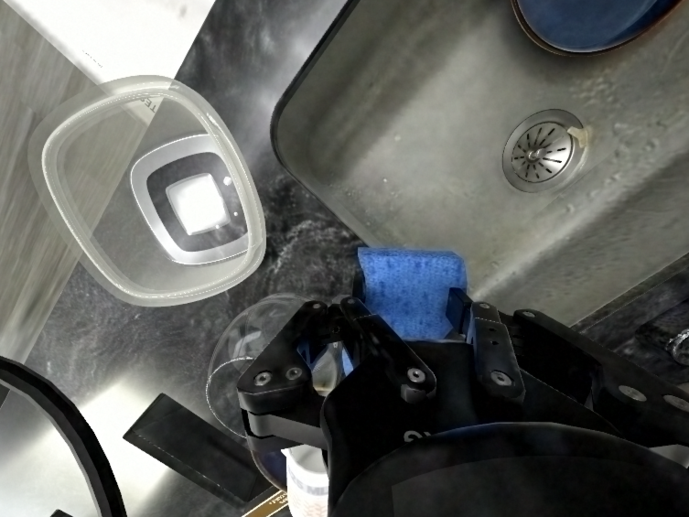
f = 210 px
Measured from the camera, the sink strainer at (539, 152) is 31.9 cm away.
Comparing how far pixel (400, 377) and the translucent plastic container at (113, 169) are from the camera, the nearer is pixel (400, 377).
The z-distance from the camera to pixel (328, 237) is 22.8 cm.
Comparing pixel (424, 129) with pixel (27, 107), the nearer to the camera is pixel (424, 129).
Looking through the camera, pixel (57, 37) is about 29.6 cm away.
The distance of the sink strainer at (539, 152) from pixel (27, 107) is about 206.2 cm.
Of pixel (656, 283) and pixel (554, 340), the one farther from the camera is pixel (656, 283).
